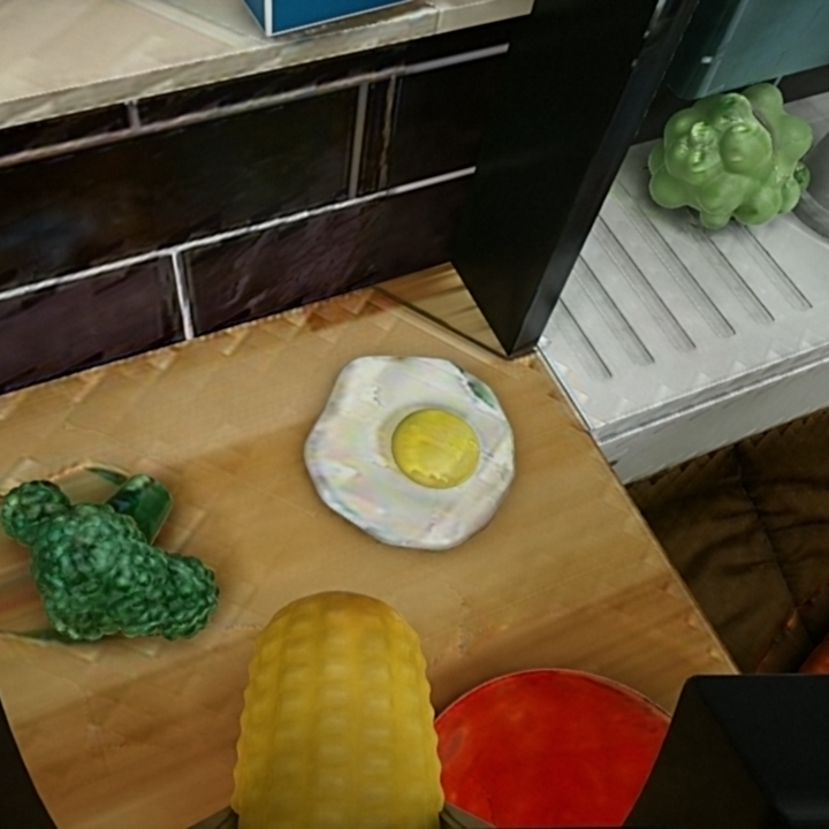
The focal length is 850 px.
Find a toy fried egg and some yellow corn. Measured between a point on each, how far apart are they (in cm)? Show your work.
Toy fried egg: pixel (430, 491), depth ≈ 26.9 cm
Yellow corn: pixel (332, 660), depth ≈ 14.1 cm
Difference across the image ≈ 3.2 cm
Depth difference = 26.9 - 14.1 = 12.8 cm
Straight-line distance = √(difference across the image² + depth difference²) = √(3.2² + 12.8²) = 13.2 cm
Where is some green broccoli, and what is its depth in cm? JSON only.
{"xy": [128, 577], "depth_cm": 22.0}
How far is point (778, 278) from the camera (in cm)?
33.4
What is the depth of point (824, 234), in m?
0.344
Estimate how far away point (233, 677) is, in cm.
24.2
